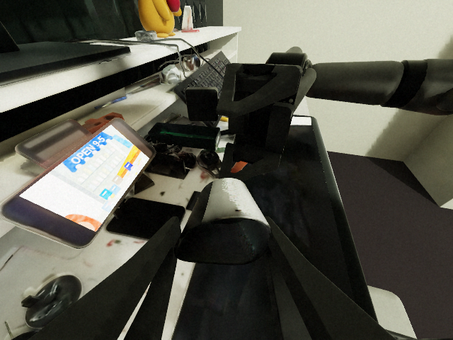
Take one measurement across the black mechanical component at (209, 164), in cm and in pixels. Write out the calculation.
Physical size ≈ 4.9 cm
Edge pixels: (205, 171), (217, 154)
Apparent size = √((217 - 205)² + (171 - 154)²) = 21 px
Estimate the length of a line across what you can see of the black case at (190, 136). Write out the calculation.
Physical size ≈ 18.5 cm
Edge pixels: (148, 133), (220, 139)
Apparent size = √((220 - 148)² + (139 - 133)²) = 72 px
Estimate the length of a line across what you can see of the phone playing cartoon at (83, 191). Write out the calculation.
Physical size ≈ 8.2 cm
Edge pixels: (59, 159), (106, 222)
Apparent size = √((106 - 59)² + (222 - 159)²) = 79 px
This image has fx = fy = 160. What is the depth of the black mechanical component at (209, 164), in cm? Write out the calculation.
Depth = focal length × physical size / apparent size = 160 × 4.9 / 21 = 37.3 cm
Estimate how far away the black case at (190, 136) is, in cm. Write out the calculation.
Depth = focal length × physical size / apparent size = 160 × 18.5 / 72 = 41.1 cm
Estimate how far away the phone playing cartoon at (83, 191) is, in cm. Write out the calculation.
Depth = focal length × physical size / apparent size = 160 × 8.2 / 79 = 16.6 cm
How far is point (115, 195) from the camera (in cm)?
20.4
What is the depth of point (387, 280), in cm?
84.5
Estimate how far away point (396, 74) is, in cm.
22.7
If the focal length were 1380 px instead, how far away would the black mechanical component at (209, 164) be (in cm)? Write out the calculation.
Depth = focal length × physical size / apparent size = 1380 × 4.9 / 21 = 322.0 cm
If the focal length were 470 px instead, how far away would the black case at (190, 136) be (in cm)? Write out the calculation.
Depth = focal length × physical size / apparent size = 470 × 18.5 / 72 = 120.8 cm
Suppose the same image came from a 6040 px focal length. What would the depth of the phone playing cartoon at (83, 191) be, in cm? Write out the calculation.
Depth = focal length × physical size / apparent size = 6040 × 8.2 / 79 = 626.9 cm
